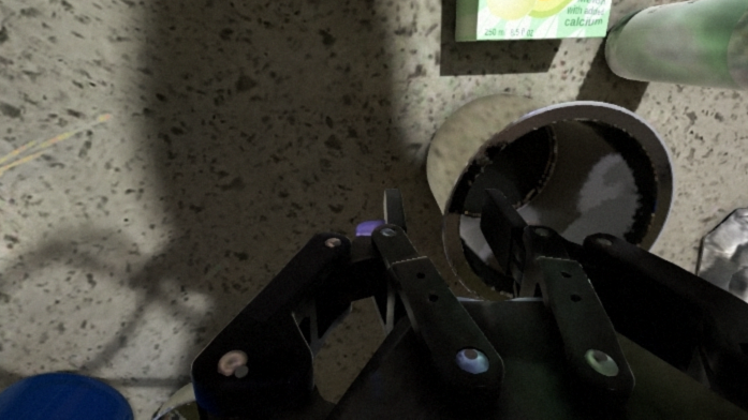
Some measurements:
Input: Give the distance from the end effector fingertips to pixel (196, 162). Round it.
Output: 15 cm
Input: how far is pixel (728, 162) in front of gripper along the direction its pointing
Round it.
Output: 7 cm
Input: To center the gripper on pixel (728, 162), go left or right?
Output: right
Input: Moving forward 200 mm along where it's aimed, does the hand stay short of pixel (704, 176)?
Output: no
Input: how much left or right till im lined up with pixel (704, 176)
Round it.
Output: 20 cm to the right
